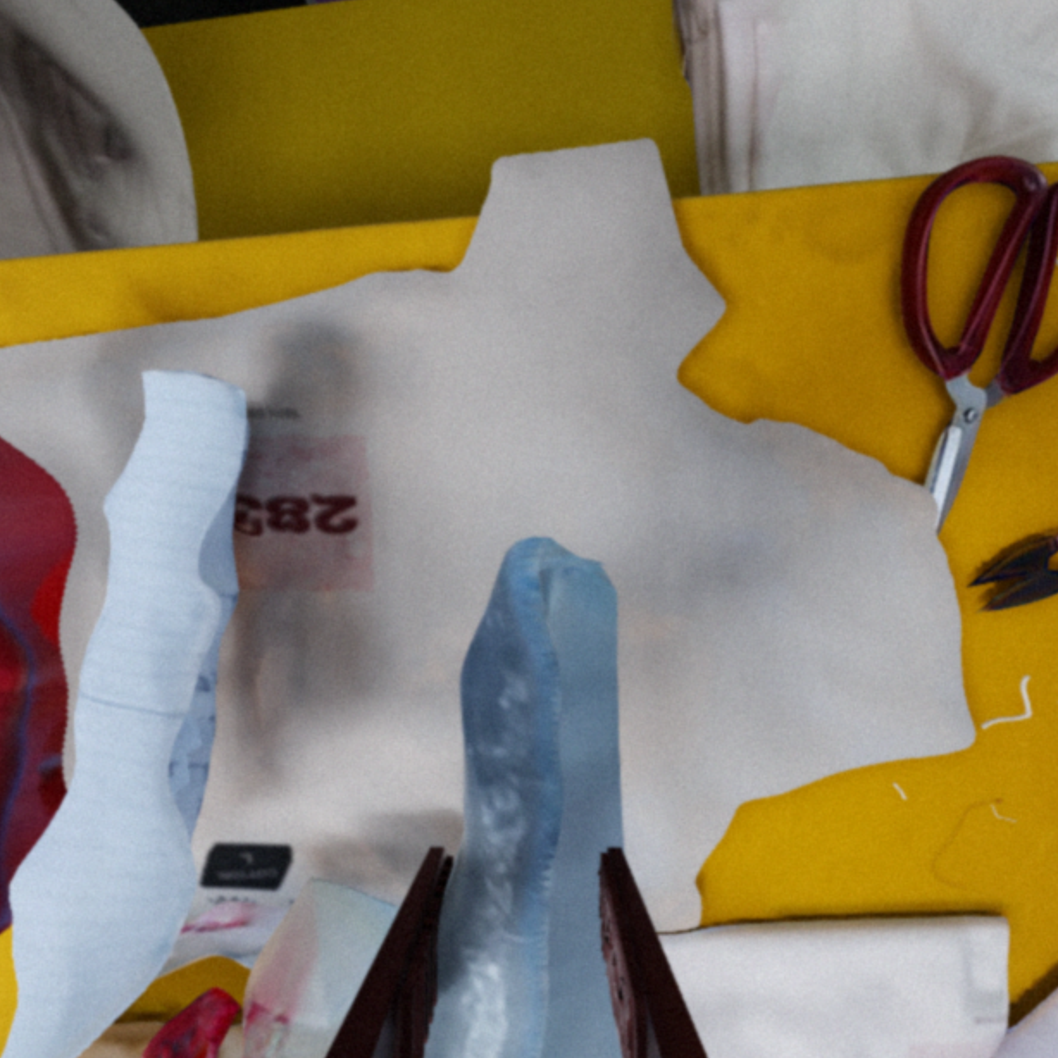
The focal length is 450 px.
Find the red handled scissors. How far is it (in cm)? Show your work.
Location: (1051, 204)
Edges: (901, 253), (1052, 377)
Apparent size = sqrt((1052 - 901)^2 + (377 - 253)^2) = 195 px
Actual size: about 8.0 cm
Distance = focal length * actual size / apparent size = 450 * 8.0 / 195 = 18.5 cm
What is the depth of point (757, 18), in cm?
35.7
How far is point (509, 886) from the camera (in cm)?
9.1
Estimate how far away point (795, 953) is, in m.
0.228
